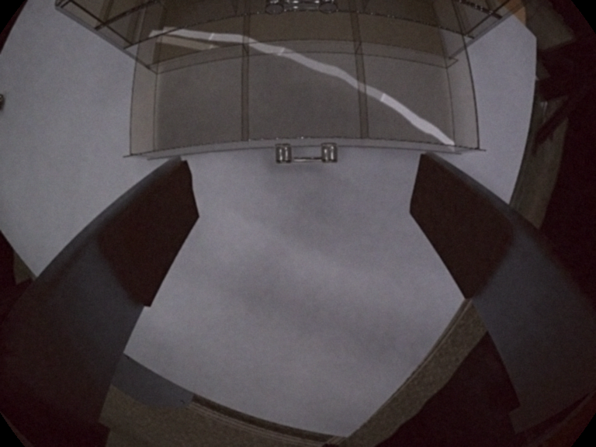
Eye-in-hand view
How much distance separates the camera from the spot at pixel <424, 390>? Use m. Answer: 0.876 m
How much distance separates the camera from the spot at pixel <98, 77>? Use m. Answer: 0.134 m
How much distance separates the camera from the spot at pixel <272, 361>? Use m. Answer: 0.173 m
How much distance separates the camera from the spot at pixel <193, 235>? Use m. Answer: 0.156 m
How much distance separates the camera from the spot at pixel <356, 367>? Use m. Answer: 0.174 m
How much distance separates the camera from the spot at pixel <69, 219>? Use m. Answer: 0.156 m
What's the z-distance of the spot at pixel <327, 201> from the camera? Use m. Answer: 0.151 m
